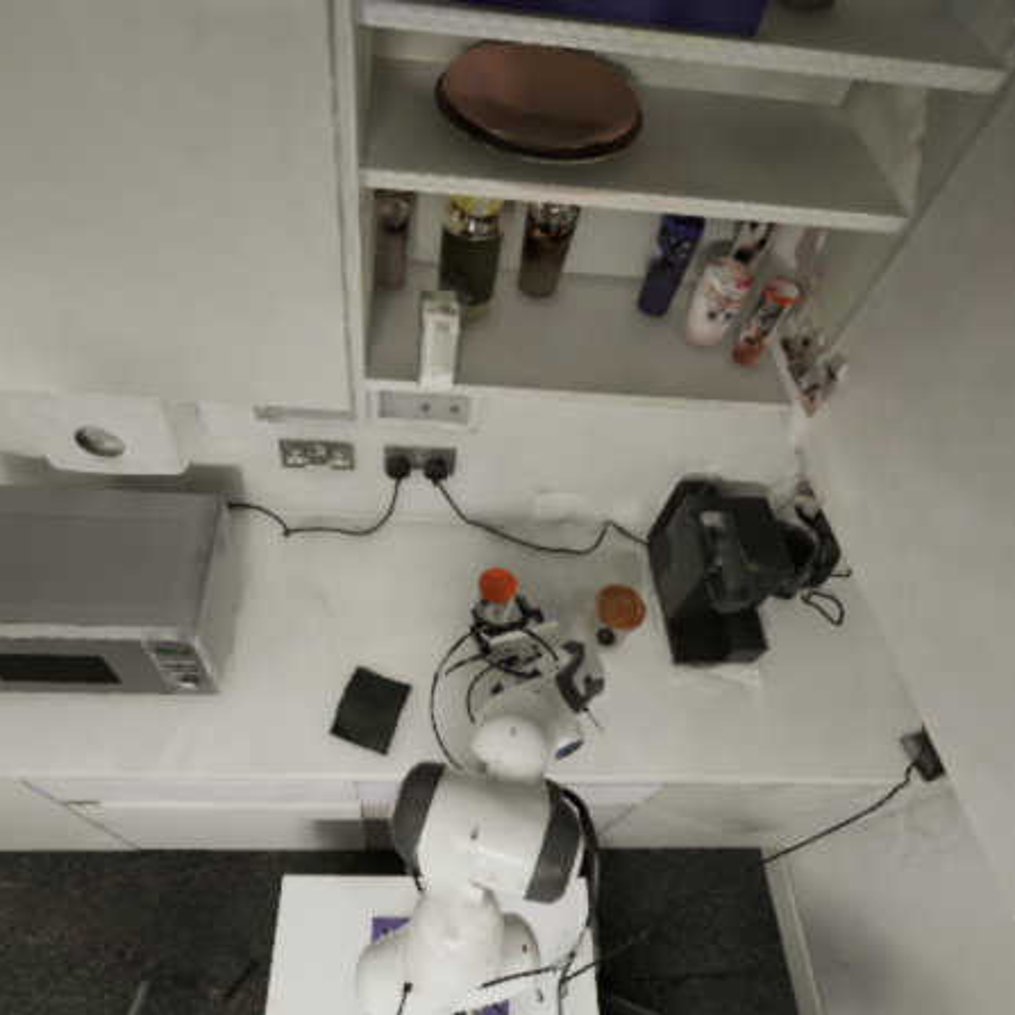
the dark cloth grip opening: 0.115m
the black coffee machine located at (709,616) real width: 0.266m
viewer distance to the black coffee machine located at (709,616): 1.447m
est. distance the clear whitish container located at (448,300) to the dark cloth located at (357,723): 0.825m
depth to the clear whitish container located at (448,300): 0.748m
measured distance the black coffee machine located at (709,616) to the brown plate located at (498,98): 1.059m
